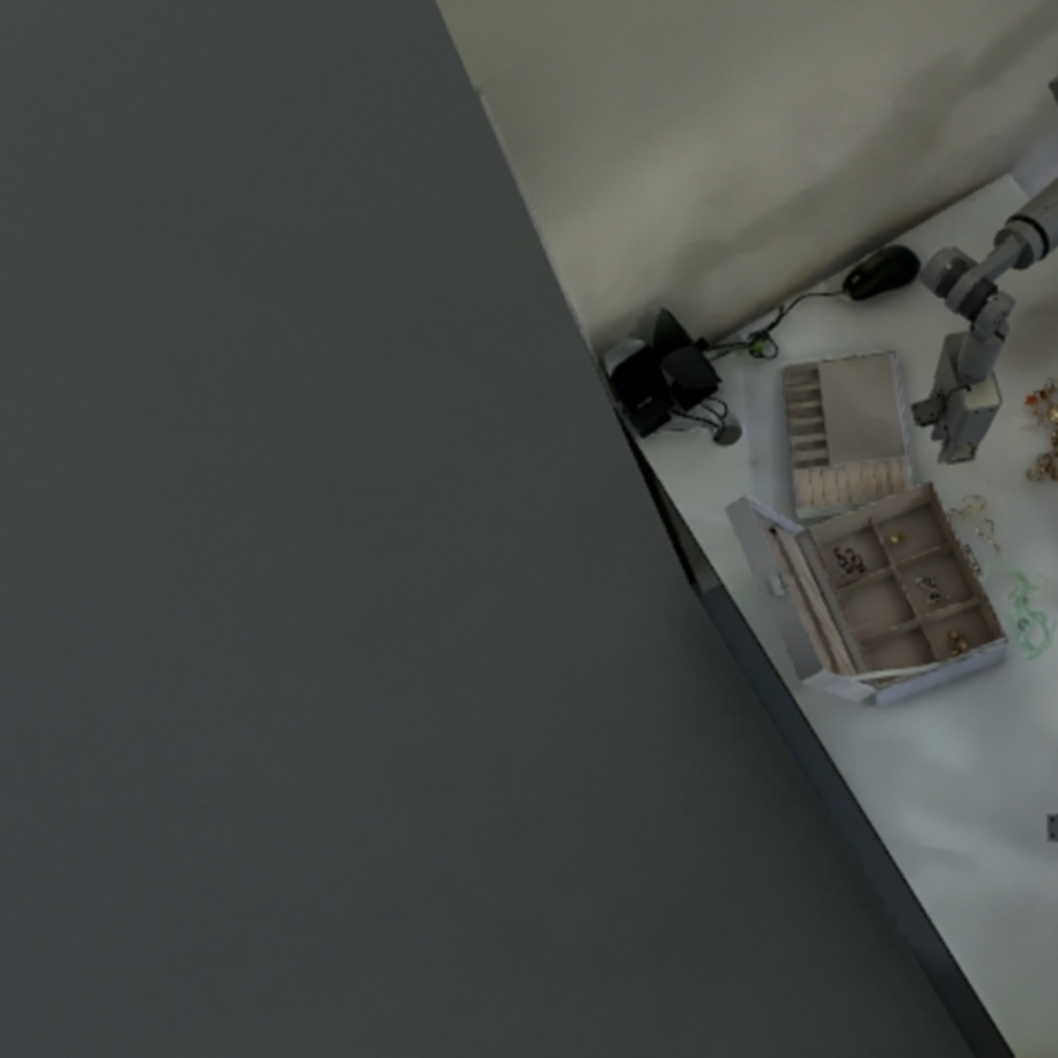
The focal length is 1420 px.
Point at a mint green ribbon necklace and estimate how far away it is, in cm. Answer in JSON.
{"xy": [1021, 625], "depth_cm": 172.9}
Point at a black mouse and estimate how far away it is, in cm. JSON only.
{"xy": [881, 270], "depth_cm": 192.3}
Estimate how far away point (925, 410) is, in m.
1.653
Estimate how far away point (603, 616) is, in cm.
264.3
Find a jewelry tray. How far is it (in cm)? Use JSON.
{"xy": [803, 418], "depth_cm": 187.9}
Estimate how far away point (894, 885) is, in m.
2.364
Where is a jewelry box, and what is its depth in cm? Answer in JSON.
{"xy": [859, 636], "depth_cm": 176.3}
